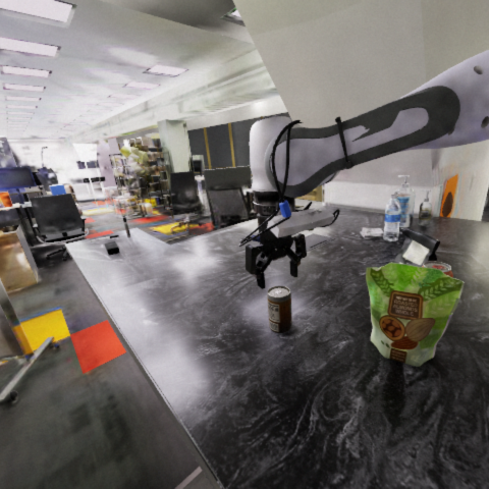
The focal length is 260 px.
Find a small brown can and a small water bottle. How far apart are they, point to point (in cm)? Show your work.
Small brown can: at (281, 316), depth ≈ 61.4 cm
Small water bottle: at (392, 218), depth ≈ 114.8 cm
Gap across the image ≈ 57.8 cm
Depth gap = 114.8 − 61.4 = 53.4 cm
Straight-line distance = √(gap across the image² + depth gap²) = √(57.8² + 53.4²) = 78.7 cm
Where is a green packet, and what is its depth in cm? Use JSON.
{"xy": [418, 302], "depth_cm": 50.5}
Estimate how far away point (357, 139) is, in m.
0.346
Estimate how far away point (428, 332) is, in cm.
50.3
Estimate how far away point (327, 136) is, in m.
0.357
